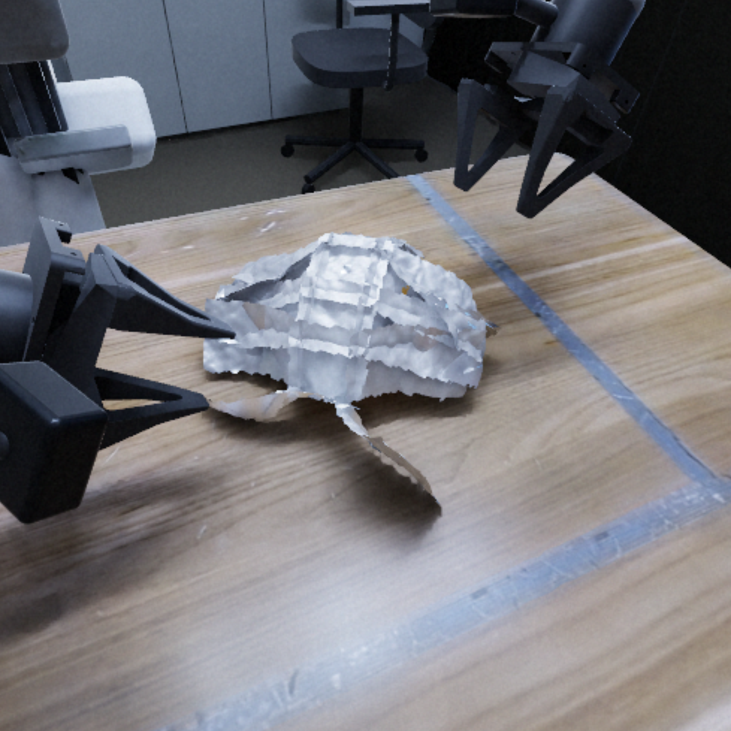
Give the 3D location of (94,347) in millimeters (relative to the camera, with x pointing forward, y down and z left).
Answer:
(250, -8, 120)

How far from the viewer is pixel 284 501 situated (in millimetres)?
362

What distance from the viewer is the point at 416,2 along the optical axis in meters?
1.758

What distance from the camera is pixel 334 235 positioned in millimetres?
402

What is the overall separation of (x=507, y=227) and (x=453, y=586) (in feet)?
1.306

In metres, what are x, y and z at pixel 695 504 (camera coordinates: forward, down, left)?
(0.374, 0.091, -0.216)

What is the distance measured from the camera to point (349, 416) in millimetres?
355

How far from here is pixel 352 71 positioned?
1.918 m

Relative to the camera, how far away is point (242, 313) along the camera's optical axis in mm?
425

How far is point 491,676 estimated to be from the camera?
0.297 metres

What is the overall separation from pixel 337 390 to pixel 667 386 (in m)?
0.264

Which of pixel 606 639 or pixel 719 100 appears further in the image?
pixel 719 100

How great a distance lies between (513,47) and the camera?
39.7 cm

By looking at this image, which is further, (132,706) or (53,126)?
(53,126)

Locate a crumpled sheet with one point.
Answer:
[287, 328]

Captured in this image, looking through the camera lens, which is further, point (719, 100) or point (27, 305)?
point (719, 100)

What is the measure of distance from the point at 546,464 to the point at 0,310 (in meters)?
0.330

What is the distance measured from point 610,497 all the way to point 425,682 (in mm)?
172
